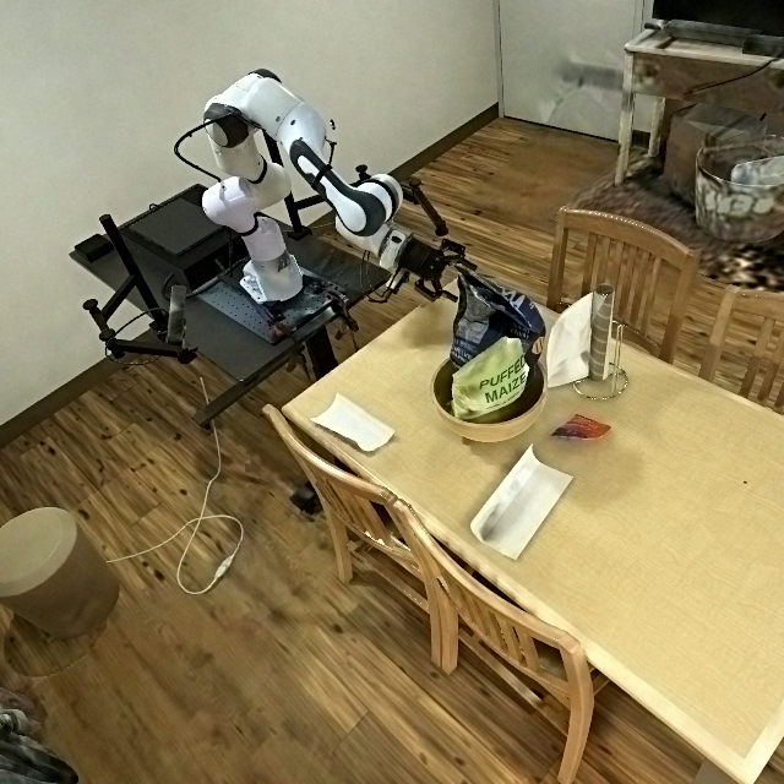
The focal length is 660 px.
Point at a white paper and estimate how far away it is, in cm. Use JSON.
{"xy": [516, 516], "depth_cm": 145.7}
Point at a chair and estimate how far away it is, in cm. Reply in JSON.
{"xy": [549, 642], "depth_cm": 118.6}
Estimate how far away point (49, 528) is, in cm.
215.8
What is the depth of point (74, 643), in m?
2.298
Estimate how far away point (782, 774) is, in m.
1.700
